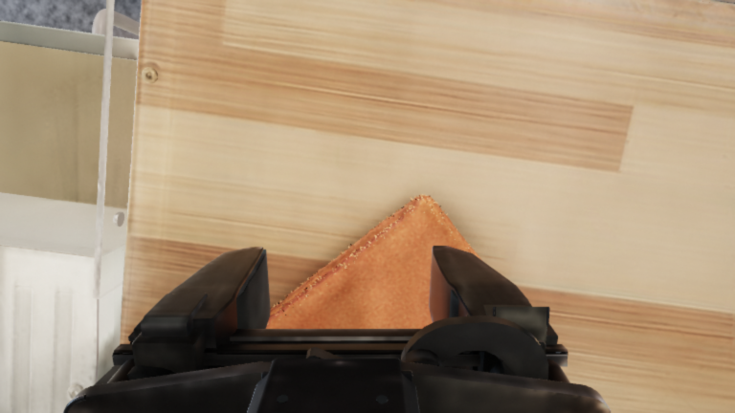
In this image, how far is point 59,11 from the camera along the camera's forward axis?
2.319 feet

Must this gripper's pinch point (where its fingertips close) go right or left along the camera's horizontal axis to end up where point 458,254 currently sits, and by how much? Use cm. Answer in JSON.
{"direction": "right", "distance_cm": 3.3}

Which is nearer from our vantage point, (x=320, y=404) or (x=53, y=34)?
(x=320, y=404)

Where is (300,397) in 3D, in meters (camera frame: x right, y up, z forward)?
(-0.011, -0.031, 0.079)

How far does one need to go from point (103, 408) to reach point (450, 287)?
79 millimetres

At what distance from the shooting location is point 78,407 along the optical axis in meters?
0.089

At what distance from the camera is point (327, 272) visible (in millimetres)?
216

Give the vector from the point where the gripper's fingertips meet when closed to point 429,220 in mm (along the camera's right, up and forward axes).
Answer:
(32, 16, 56)

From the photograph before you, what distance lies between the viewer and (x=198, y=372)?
89 millimetres

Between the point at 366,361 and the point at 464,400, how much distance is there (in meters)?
0.019

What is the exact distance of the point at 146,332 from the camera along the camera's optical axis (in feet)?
0.332

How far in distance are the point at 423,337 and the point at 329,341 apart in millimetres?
28

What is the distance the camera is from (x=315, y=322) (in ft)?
0.708

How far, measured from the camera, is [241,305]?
0.387 feet

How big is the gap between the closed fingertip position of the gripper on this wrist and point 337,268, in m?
0.063

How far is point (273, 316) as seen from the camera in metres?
0.214

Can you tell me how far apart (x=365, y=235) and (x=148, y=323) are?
0.417 ft

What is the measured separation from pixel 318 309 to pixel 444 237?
64 millimetres

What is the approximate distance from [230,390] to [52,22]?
82.0 centimetres

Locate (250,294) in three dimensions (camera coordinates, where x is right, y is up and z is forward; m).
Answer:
(-0.031, -0.023, 0.126)

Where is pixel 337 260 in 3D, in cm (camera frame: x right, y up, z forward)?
(-1.4, -2.5, 21.9)

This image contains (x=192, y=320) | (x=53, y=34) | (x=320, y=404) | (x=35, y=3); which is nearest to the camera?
(x=320, y=404)

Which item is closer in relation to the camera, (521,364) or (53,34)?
(521,364)

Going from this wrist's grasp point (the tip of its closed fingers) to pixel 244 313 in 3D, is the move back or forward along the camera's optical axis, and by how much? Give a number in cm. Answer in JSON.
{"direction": "back", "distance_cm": 3.3}

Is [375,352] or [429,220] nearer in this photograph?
[375,352]

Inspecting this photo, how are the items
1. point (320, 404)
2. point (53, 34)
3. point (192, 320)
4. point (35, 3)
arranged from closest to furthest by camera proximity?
point (320, 404) → point (192, 320) → point (53, 34) → point (35, 3)

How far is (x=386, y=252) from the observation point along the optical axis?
20.9 cm
